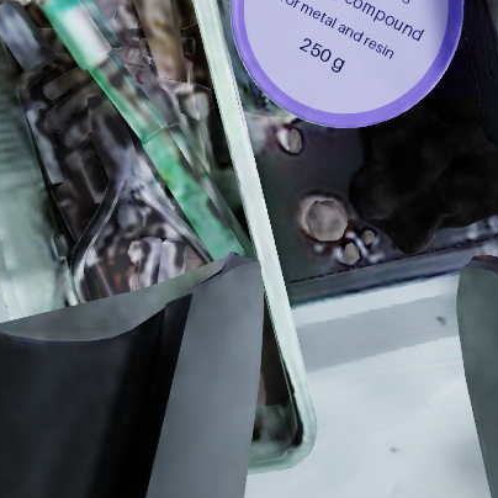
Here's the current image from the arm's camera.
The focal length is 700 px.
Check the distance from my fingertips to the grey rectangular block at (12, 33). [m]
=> Approximately 0.288 m
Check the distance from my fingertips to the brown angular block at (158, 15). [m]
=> Approximately 0.254 m
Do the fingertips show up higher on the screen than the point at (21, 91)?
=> No
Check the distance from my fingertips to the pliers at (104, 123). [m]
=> Approximately 0.262 m
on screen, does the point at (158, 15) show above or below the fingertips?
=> Above
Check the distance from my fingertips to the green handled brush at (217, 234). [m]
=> Approximately 0.238 m
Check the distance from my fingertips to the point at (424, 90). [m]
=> Approximately 0.187 m
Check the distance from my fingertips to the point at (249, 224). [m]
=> Approximately 0.212 m
